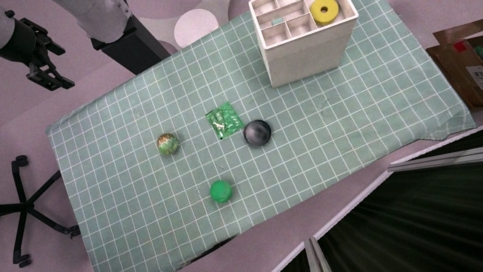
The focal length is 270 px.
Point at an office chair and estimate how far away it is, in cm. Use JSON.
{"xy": [9, 209], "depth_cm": 152.2}
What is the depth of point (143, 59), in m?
1.14
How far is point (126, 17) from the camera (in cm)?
96.5
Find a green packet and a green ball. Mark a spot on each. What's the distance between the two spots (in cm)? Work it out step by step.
Green packet: at (223, 121), depth ≈ 85.4 cm
Green ball: at (219, 191), depth ≈ 75.8 cm
Gap across the image ≈ 20.0 cm
Depth gap = 85.4 − 75.8 = 9.6 cm
Distance = √(gap across the image² + depth gap²) = √(20.0² + 9.6²) = 22.2 cm
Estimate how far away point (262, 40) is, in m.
0.61
